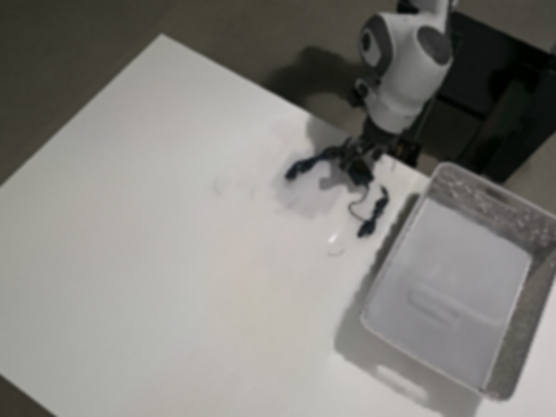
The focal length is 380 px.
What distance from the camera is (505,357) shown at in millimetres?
640

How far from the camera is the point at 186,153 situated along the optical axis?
0.951 meters

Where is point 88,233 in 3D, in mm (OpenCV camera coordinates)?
(-370, 45, 929)

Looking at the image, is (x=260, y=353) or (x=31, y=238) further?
(x=31, y=238)

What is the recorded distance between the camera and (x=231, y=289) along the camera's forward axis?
83.1 cm

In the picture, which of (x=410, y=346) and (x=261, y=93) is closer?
(x=410, y=346)

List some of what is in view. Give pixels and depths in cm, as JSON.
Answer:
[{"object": "black power cord", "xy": [365, 179], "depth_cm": 80.3}, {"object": "gray container", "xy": [465, 278], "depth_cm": 73.2}]

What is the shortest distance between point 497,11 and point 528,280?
5.938 ft

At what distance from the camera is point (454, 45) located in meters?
1.115

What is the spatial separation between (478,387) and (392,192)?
42.8 centimetres

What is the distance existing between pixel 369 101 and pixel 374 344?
18.61 inches

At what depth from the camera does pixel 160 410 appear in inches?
31.02

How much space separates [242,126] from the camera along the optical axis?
949 mm

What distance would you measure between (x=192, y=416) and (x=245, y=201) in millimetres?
415

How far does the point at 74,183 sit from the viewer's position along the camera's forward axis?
97.5 cm

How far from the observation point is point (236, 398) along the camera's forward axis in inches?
30.13

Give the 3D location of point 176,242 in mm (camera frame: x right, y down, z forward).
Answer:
(-193, 66, 886)

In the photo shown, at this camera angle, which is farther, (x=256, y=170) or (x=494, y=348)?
(x=256, y=170)
